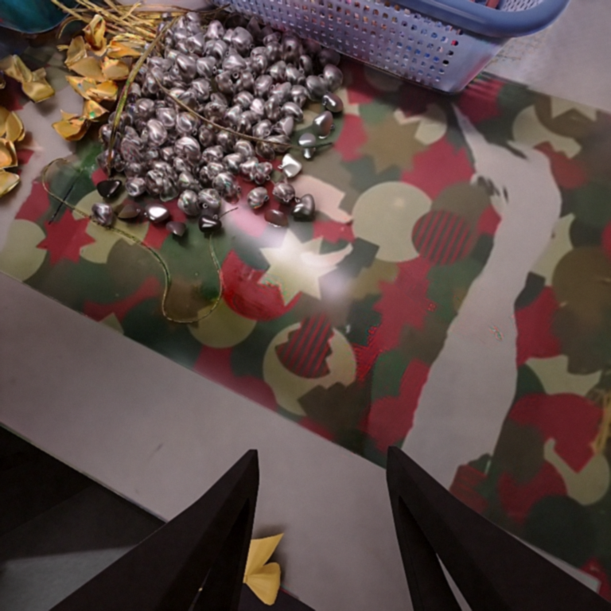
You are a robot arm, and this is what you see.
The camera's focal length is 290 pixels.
Let me know the depth of the shiny rounded trinket at <105, 210>. (Unit: centimeters) -> 19.7
How far from the camera would you say the yellow folded decoration at <91, 66> is? (Unit: centimeters) -> 21.5
I want to know how far the point at <523, 231> is from the camera. (Unit: centimeters) -> 19.1
